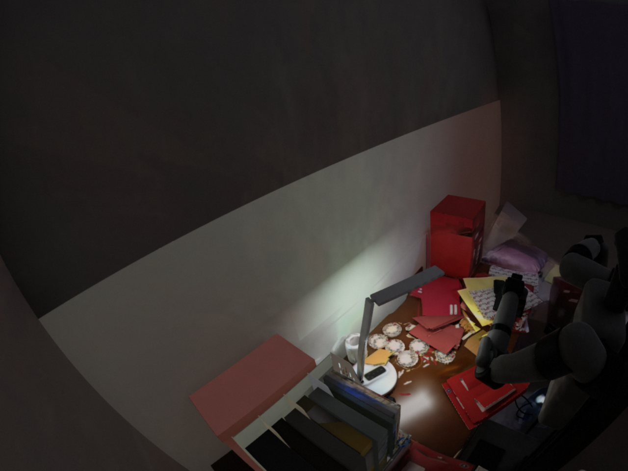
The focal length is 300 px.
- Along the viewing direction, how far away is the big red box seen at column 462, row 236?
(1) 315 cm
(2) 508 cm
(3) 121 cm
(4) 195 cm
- 3
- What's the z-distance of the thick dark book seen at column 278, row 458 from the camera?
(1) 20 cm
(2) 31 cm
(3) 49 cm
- 3
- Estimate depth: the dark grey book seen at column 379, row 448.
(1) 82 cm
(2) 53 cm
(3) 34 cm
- 2
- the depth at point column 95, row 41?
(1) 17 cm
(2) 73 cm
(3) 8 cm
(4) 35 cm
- 4
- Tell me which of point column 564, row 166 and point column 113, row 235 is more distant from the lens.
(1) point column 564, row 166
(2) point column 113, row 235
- 1
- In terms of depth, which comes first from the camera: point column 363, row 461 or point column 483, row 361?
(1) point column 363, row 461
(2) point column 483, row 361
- 1
